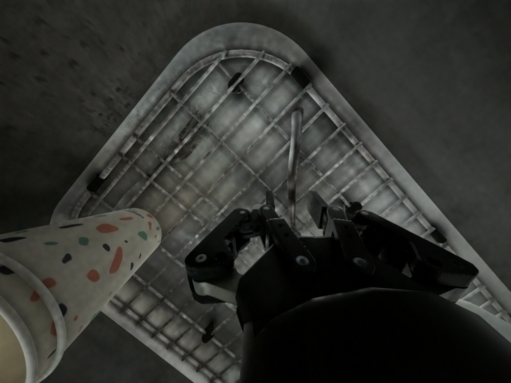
Question: fingertips to the sink grid located at column 299, row 73, forward component along the gripper's axis only, in centimetres?
Answer: approximately 3.7 cm

Question: fingertips to the surface at column 195, row 68, forward component along the gripper's axis only, in centimetres?
Answer: approximately 4.0 cm

Question: fingertips to the surface at column 281, row 5, forward component along the gripper's axis only, in centimetres?
Answer: approximately 2.7 cm

Question: fingertips to the surface at column 324, row 73, forward component along the gripper's axis only, in centimetres?
Answer: approximately 3.3 cm

Question: How far is the sink grid located at column 299, row 73 displaced vertically from the end effector's aim, in the end effector frame, in centimetres?
Answer: up: 12.0 cm

Question: Across and up/down, how far is the surface at column 324, row 73 from where the TCP is pointing, in centimetres?
Answer: right: 3.0 cm, then up: 11.9 cm

Question: Across and up/down, how far is the surface at column 281, row 5 from where the TCP is pointing, in centimetres?
Answer: left: 1.5 cm, then up: 16.4 cm

